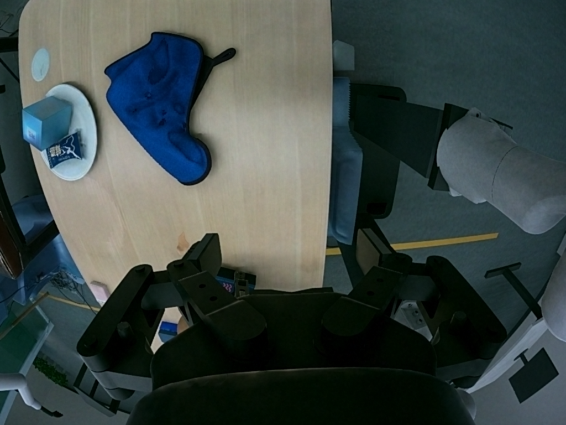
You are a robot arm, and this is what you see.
Operator: The dark blue snack packet at pixel (64, 150) is how far from the light blue box at pixel (42, 117)? Answer in centimeters.
Robot: 9.5 cm
Operator: Where along the depth axis is the dark blue snack packet at pixel (64, 150), counting from the camera? Answer in centimeters.
Robot: 34.5 cm
Operator: Let me know the depth of the pale blue round disc at pixel (41, 77). Answer in centimeters.
Robot: 28.0 cm
Operator: What's the camera's distance to the light blue box at pixel (42, 117)? Answer in centimeters.
Robot: 26.1 cm
Operator: Which one is more distant from the lens: pixel (143, 95) or pixel (207, 216)?
Robot: pixel (207, 216)
Operator: How big is the depth gap between pixel (112, 138) and pixel (228, 424)? Answer in centimeters.
Robot: 34.9 cm
